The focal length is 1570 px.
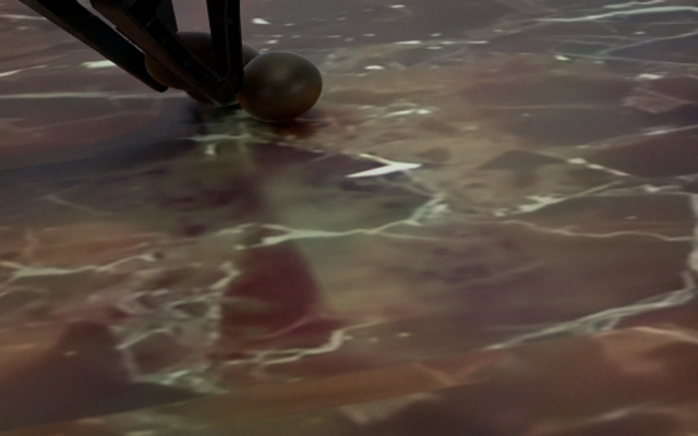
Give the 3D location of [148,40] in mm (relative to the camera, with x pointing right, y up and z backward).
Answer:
(-72, 64, -564)

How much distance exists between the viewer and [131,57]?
2.033 ft

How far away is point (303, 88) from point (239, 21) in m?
0.043

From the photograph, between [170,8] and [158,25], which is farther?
[170,8]

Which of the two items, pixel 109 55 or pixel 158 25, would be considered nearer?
pixel 158 25

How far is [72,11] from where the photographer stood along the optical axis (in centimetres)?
60.0

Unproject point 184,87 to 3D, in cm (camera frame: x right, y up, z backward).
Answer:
(-6.4, 5.1, -61.6)

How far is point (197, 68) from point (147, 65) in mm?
25

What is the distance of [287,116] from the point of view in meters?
0.628

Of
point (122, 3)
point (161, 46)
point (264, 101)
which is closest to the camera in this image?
point (122, 3)

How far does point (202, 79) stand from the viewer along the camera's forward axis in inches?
23.64

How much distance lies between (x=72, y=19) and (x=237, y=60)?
0.065m

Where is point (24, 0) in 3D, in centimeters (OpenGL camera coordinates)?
(-12.4, 8.3, -59.9)

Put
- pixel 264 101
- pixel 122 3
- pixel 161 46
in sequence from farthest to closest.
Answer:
1. pixel 264 101
2. pixel 161 46
3. pixel 122 3

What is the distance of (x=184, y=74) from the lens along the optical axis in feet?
1.929

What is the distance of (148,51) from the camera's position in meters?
0.580

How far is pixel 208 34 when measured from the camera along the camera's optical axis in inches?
24.25

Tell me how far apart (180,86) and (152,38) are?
55 millimetres

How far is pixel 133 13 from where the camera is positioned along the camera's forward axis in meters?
0.558

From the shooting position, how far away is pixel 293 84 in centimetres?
62.5

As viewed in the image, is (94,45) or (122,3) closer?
(122,3)

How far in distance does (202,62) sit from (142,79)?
43 millimetres
